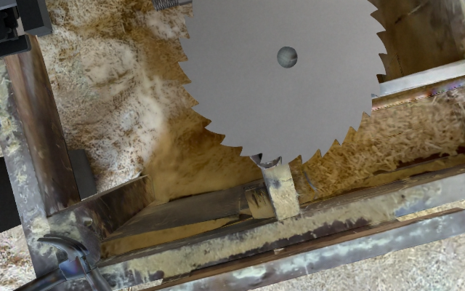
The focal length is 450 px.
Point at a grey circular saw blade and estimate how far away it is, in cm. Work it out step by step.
Pixel: (290, 97)
Edges: (189, 82), (379, 82)
Apparent size = 379 - 189 = 190 px
Real size ≈ 27.9 cm
Distance from the camera = focal length · real size / apparent size = 450 · 27.9 / 190 = 66.1 cm
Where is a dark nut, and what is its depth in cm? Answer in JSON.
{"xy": [257, 157], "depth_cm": 64.6}
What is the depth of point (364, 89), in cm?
66.1
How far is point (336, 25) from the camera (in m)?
0.642
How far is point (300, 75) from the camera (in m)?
0.639
